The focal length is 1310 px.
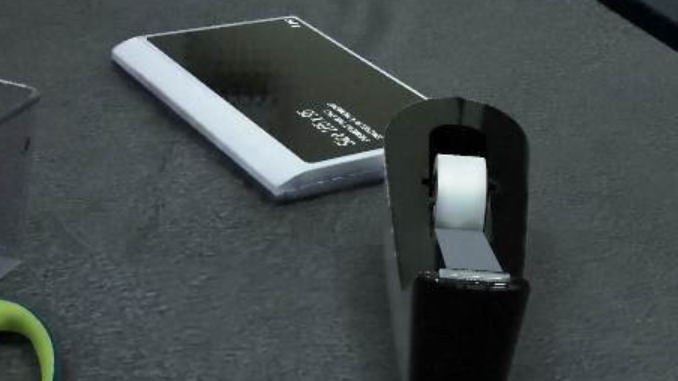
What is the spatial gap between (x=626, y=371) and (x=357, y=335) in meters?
0.109

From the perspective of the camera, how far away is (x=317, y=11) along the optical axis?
0.885m

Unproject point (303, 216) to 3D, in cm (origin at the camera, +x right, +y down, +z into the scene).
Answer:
(-1.6, 1.2, 62.2)

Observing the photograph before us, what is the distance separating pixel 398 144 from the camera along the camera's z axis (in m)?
0.560

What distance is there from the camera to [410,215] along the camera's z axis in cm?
52.5

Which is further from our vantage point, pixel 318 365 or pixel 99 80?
pixel 99 80

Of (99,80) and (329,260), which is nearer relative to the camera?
(329,260)

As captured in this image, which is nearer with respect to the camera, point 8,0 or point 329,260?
point 329,260

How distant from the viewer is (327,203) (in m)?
0.634

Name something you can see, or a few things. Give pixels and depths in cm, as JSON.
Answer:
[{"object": "black tape dispenser", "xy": [477, 288], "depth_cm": 45.0}]

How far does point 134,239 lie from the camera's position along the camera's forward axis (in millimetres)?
592

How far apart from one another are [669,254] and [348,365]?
18.3 cm

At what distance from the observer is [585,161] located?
2.297 feet

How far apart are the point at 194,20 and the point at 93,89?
12.9 cm

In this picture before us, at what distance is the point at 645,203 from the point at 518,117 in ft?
0.371

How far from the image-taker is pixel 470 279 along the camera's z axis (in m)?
0.450

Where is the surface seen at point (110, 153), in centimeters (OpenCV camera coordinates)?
(-11.4, -1.9, 67.2)

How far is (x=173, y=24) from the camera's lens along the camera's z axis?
2.763 feet
